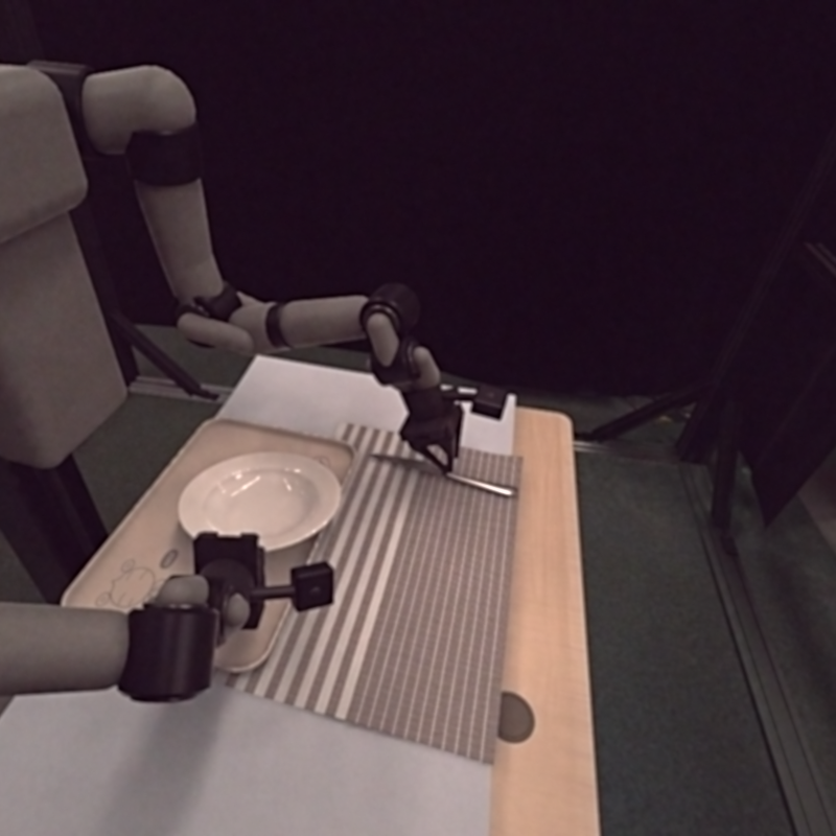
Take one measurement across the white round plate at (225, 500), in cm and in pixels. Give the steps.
True size ≈ 20.7 cm
Opposite edges: (178, 502), (339, 502)
Apparent size = 339 − 178 = 161 px
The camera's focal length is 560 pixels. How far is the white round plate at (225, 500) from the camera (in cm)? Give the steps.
Depth = focal length × true size / apparent size = 560 × 20.7 / 161 = 72.0 cm
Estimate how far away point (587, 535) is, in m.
1.58
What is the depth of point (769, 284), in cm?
139.8
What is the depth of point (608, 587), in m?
1.45
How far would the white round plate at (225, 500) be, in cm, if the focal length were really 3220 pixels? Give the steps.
Depth = focal length × true size / apparent size = 3220 × 20.7 / 161 = 414.0 cm
